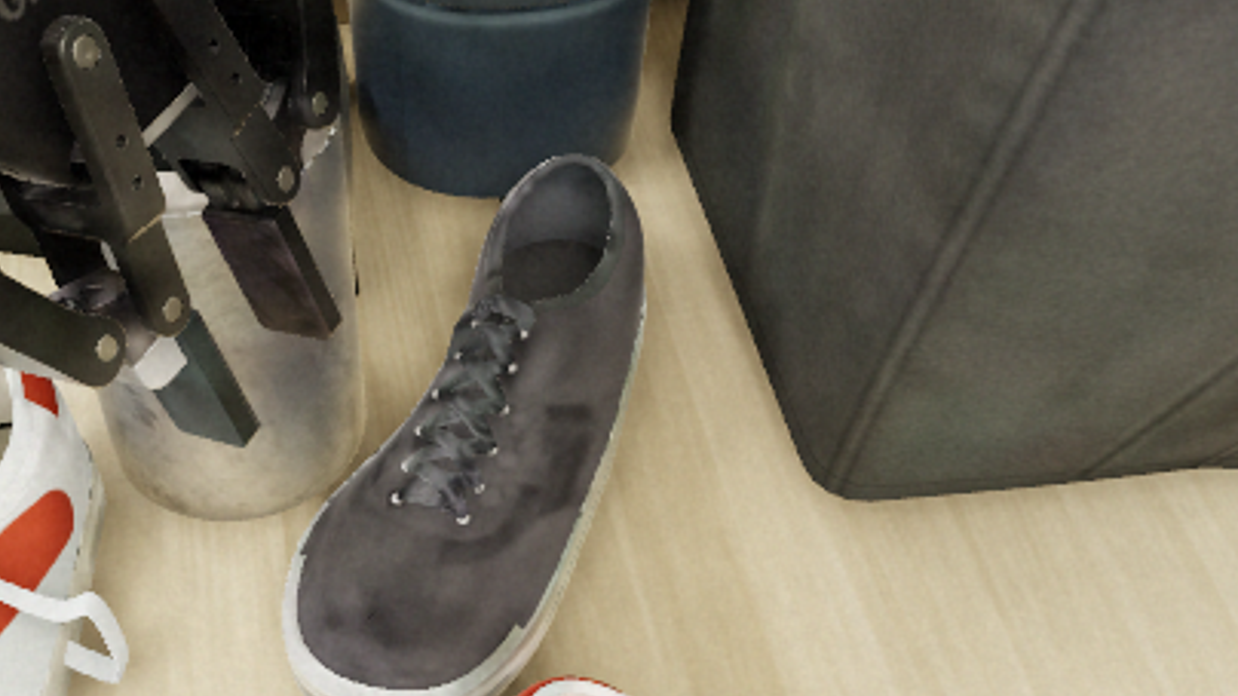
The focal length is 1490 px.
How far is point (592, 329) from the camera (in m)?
0.558
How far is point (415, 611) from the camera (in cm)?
49.3
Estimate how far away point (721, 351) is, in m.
0.620
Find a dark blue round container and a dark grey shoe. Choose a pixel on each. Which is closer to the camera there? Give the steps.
Dark blue round container: pixel (491, 133), depth ≈ 64.4 cm
Dark grey shoe: pixel (436, 627), depth ≈ 49.2 cm
Depths: 49.2 < 64.4
Closer to the camera: dark grey shoe
